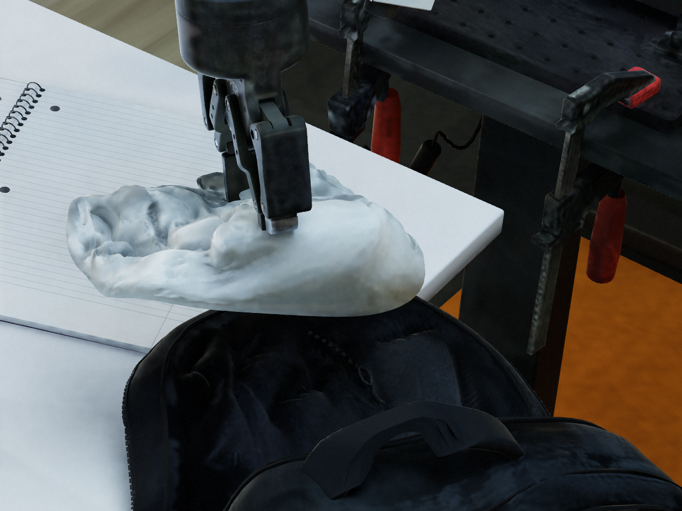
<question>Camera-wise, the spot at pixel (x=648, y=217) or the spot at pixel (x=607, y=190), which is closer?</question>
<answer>the spot at pixel (x=607, y=190)</answer>
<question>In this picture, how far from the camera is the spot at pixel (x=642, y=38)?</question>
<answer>198 cm</answer>
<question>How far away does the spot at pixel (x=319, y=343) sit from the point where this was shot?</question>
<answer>166 cm</answer>
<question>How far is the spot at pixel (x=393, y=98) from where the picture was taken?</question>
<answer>206 cm</answer>
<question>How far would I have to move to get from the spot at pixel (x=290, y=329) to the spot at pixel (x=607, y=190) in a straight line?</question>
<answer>38 cm</answer>
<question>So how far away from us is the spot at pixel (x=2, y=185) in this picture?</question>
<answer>183 cm</answer>
